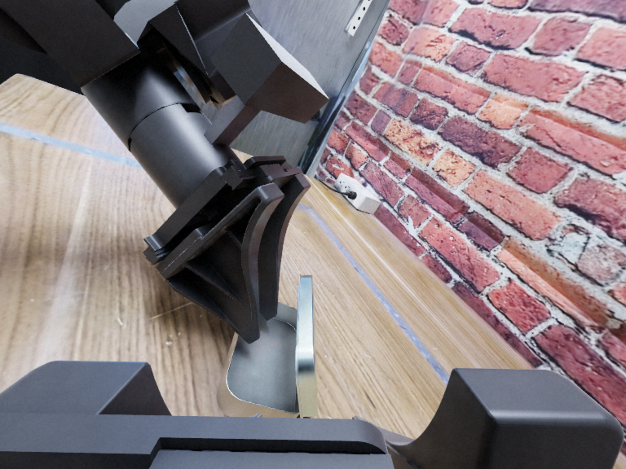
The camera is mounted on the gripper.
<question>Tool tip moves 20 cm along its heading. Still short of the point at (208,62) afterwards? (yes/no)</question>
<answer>No</answer>
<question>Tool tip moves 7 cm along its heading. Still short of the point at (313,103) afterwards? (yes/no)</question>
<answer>Yes</answer>
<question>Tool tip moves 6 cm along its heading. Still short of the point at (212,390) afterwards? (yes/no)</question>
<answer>No</answer>
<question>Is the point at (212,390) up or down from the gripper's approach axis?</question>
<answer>Down</answer>
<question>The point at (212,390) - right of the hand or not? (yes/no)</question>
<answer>No</answer>
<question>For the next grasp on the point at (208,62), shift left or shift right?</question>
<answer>left</answer>
